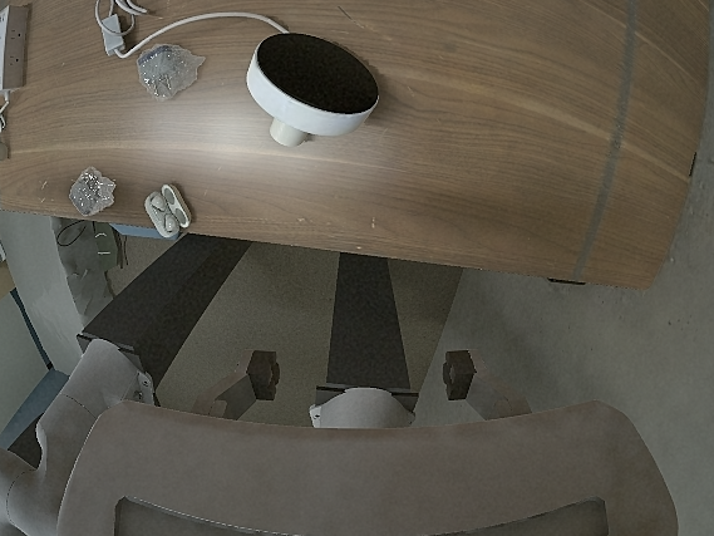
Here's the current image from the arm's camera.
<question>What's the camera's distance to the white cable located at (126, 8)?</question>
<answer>About 211 mm.</answer>
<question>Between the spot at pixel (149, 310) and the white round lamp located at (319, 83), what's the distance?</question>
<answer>About 585 mm.</answer>
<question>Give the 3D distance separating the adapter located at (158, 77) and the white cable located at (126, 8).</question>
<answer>About 102 mm.</answer>
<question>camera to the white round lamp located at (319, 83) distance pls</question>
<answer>About 235 mm.</answer>
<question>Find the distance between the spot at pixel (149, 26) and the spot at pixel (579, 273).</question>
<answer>About 679 mm.</answer>
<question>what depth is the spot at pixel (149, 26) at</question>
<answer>About 262 mm.</answer>
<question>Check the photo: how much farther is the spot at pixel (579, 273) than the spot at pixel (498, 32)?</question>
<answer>About 140 mm.</answer>
